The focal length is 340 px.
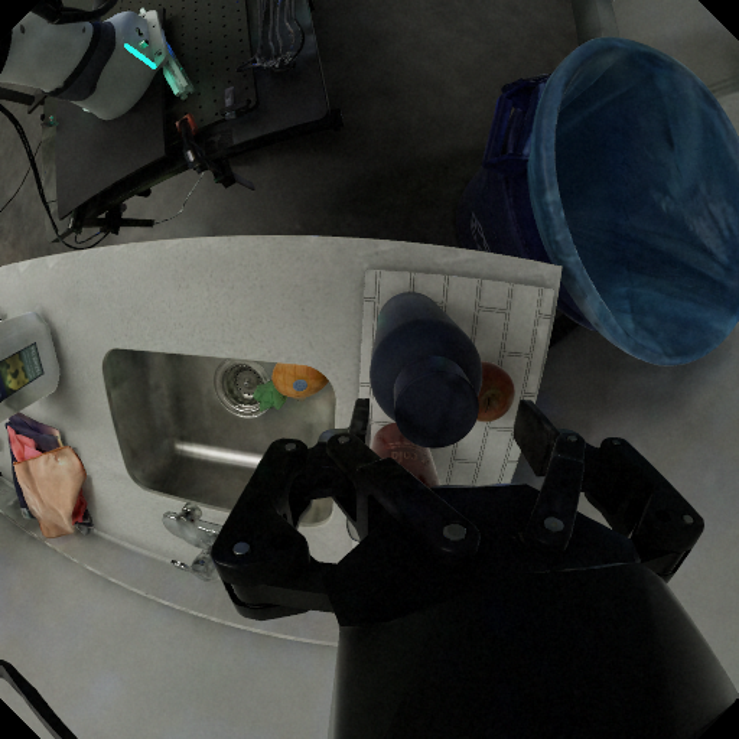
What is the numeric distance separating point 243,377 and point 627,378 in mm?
909

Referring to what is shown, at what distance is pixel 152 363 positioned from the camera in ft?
1.836

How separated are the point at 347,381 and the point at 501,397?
0.582 ft

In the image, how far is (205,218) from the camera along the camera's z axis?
1154mm

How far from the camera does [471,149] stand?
1027 mm

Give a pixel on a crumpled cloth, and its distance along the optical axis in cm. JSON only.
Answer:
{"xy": [44, 494], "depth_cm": 43.9}

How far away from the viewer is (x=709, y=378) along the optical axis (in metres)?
0.485

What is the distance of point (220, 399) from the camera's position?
23.39 inches

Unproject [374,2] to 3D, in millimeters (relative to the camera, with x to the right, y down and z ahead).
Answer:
(21, -1504, 806)

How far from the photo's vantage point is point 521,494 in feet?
0.295

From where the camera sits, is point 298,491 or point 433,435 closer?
point 298,491

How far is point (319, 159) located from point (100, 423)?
3.592 feet

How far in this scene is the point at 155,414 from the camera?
23.04 inches

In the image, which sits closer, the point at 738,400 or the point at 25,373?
the point at 25,373

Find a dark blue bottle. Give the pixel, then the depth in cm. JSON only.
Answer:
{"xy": [412, 337], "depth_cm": 18.9}

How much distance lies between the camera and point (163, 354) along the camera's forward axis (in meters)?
0.567

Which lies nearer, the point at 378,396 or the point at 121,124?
the point at 378,396

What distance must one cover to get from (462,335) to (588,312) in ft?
1.105

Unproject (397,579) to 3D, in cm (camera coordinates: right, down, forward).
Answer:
(0.6, 4.6, 6.4)

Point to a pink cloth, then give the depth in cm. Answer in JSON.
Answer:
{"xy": [26, 449], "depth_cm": 45.7}
